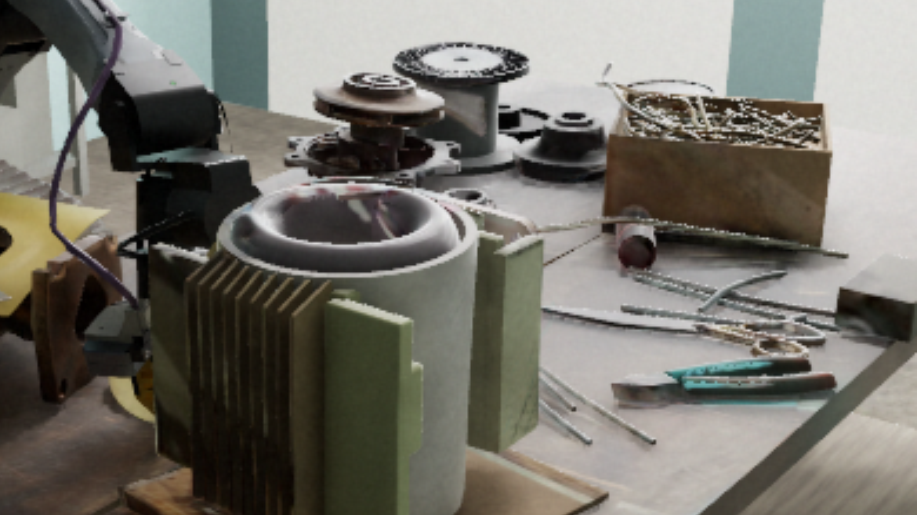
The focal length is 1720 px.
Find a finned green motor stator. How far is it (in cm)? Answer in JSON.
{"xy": [313, 379], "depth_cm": 114.1}
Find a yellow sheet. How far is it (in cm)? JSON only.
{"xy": [29, 243], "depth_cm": 149.0}
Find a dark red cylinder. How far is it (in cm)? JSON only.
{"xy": [638, 238], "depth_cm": 173.0}
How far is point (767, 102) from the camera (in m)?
1.944
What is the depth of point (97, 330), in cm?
131.9
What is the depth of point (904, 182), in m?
2.007
